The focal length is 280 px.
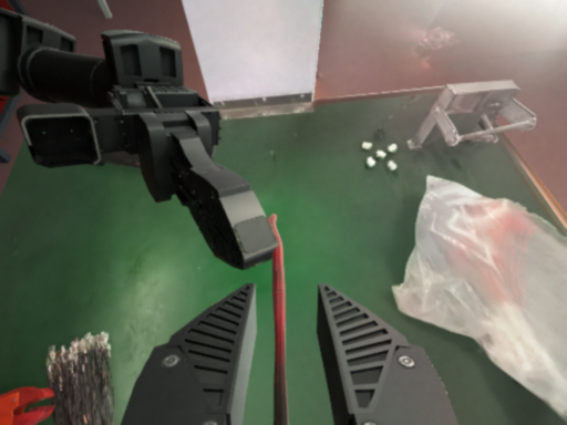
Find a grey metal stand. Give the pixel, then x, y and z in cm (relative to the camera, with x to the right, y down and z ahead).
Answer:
[521, 116], at (40.1, -16.2, 47.9)

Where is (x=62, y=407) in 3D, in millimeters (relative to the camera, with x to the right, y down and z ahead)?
(-274, 242, 352)

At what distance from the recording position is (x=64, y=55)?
40.3 cm

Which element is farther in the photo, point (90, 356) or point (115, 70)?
point (90, 356)

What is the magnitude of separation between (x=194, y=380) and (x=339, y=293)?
6.8cm

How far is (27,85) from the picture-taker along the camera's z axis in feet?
1.40

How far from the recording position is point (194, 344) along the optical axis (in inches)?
3.83

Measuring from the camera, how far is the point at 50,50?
42.0cm

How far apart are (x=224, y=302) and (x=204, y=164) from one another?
0.453ft

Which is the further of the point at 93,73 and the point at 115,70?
the point at 93,73

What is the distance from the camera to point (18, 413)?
35.1 cm

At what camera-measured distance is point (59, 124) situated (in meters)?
0.25

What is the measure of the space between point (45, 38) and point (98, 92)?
0.16 meters

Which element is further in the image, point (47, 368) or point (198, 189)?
point (47, 368)

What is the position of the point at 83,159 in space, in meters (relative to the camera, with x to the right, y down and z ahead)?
(-0.184, -0.048, 0.262)

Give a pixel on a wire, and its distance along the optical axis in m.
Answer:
(279,330), 0.148 m

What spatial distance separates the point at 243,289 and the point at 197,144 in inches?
6.02

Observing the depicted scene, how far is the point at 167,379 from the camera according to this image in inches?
3.25

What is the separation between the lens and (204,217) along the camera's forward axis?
0.722 feet

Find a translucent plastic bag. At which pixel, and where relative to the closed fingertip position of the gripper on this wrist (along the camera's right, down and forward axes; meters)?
(477,251), offset (0.264, 0.007, 0.251)
